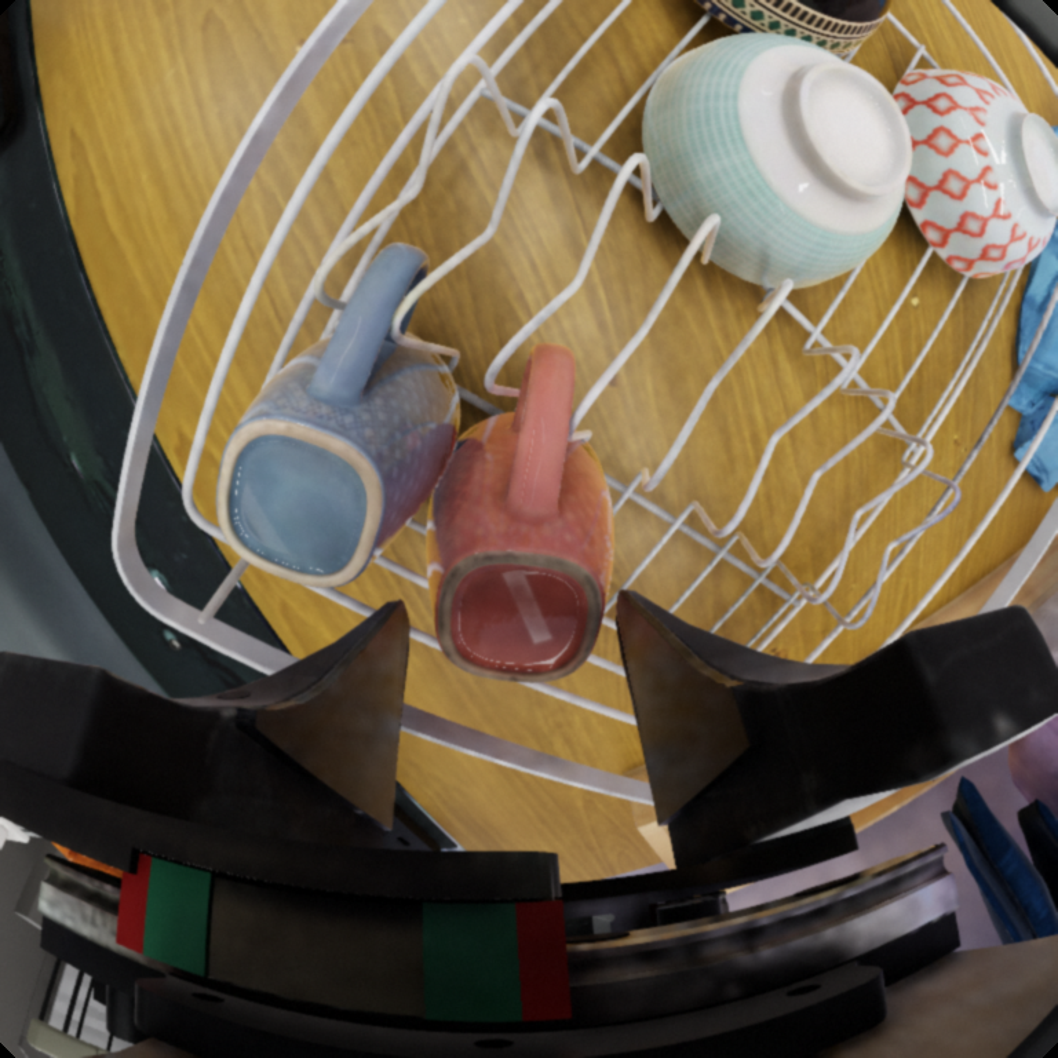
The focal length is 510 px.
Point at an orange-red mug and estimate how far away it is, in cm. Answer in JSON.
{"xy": [547, 499], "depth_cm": 13.2}
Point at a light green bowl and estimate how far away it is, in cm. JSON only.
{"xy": [784, 170], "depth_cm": 11.6}
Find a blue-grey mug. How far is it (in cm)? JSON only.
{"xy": [334, 467], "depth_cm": 11.0}
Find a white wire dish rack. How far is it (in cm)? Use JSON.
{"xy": [768, 302], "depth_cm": 15.9}
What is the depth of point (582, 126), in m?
0.166
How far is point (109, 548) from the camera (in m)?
0.232
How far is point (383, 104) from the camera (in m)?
0.154
